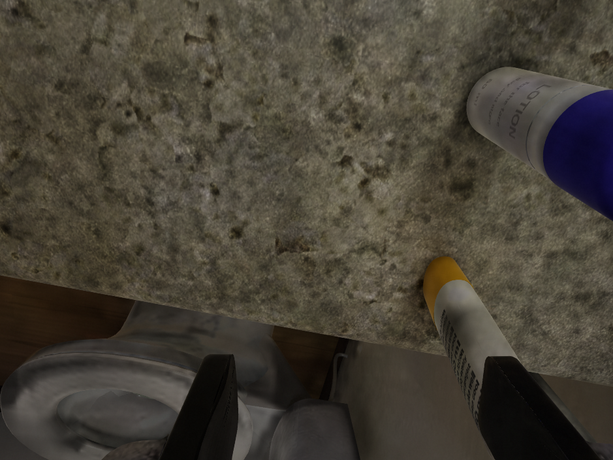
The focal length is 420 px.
How far is the spot at (254,425) from where the picture was taken in centimeters? Answer in JSON.
=> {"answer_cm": 96.7}
Estimate the distance that separates the small bottle @ (523,105) and the spot at (583,316). Answer in centimeters. Answer in JSON.
=> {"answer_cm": 18.7}
Calculate the distance from the spot at (487,162) to the spot at (424,215). Answer in centimeters. Answer in JSON.
=> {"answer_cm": 4.5}
Could you estimate how far the small bottle @ (523,105) is from the camera in centimeters? Answer in JSON.
=> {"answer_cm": 16.5}
Can you tell how far the spot at (424,251) is from the camera in centimeters? Answer in JSON.
=> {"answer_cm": 26.0}
